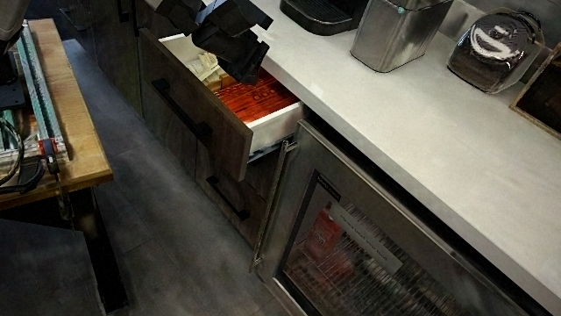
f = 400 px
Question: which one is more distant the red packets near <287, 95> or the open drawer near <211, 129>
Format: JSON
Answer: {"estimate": "red packets"}

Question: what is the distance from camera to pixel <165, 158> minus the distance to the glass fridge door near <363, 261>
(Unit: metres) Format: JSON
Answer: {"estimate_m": 0.86}

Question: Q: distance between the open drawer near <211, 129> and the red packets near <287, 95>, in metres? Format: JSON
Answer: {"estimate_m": 0.25}

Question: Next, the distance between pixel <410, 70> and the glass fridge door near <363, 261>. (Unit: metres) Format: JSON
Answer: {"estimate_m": 0.50}

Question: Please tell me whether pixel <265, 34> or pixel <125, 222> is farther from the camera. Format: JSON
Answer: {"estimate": "pixel <125, 222>"}

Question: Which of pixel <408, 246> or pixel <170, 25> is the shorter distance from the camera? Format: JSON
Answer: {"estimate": "pixel <408, 246>"}

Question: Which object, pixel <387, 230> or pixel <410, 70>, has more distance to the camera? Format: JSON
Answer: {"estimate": "pixel <410, 70>"}

